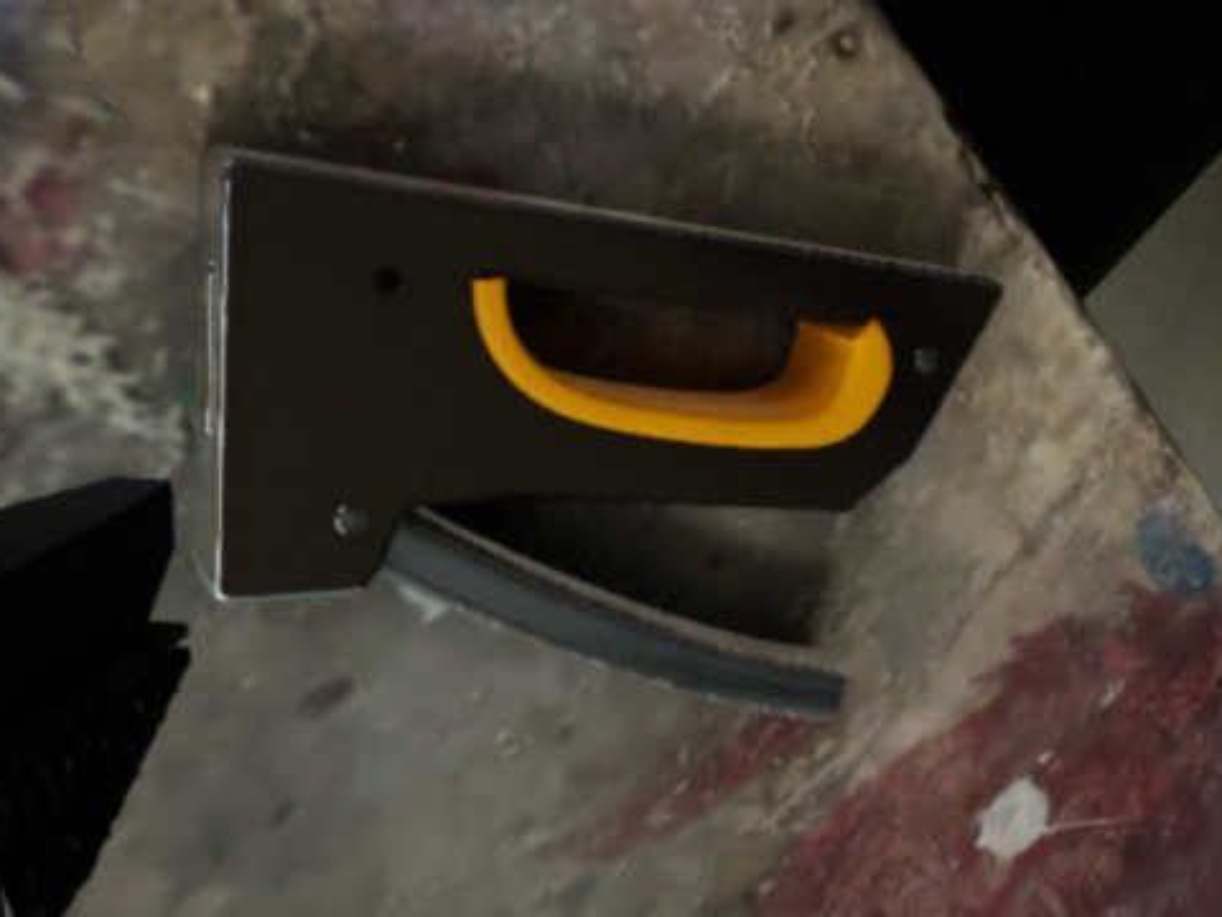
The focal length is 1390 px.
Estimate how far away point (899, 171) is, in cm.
32.3
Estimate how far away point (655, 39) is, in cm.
28.3
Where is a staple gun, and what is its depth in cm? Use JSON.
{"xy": [357, 291], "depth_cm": 24.3}
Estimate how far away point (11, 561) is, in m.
0.138
